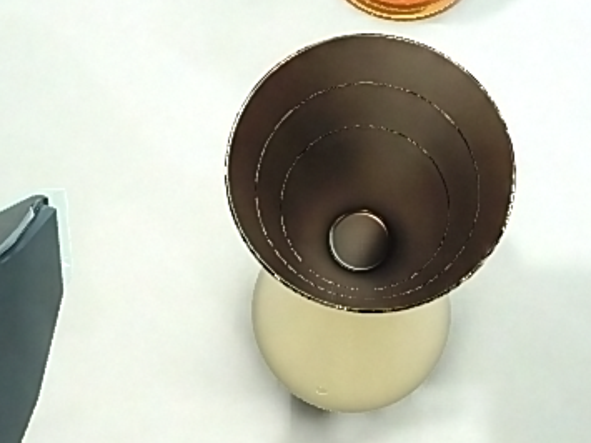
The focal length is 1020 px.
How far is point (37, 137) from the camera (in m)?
0.286
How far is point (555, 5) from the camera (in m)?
0.303
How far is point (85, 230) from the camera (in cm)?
27.6
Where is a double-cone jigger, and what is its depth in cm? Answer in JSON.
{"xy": [320, 194], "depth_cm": 18.9}
